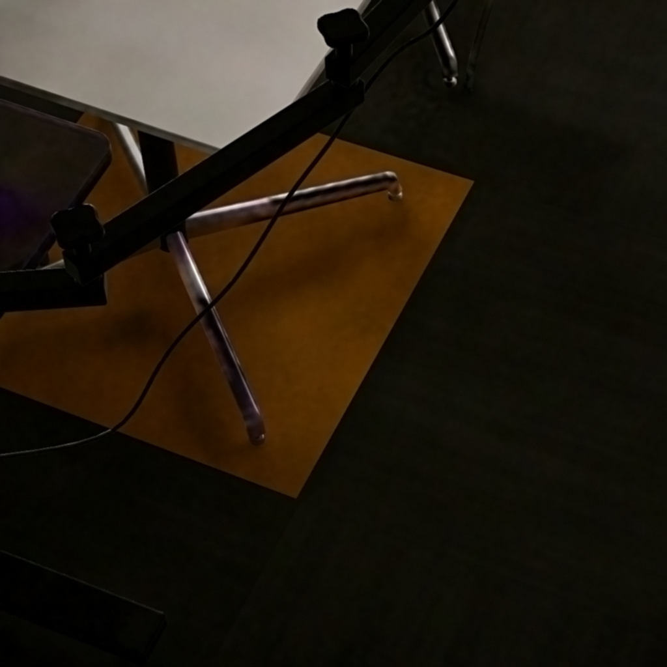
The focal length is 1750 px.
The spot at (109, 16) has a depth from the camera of 1.78 metres.
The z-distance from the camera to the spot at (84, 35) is 1.76 metres.
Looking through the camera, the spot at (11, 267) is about 1.46 metres away.
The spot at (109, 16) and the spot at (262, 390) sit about 0.74 metres from each other.
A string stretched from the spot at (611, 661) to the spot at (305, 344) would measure 0.62 metres.
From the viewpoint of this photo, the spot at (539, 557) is 2.21 metres away.
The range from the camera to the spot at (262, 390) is 2.38 metres.
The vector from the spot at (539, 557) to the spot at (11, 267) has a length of 0.97 metres.
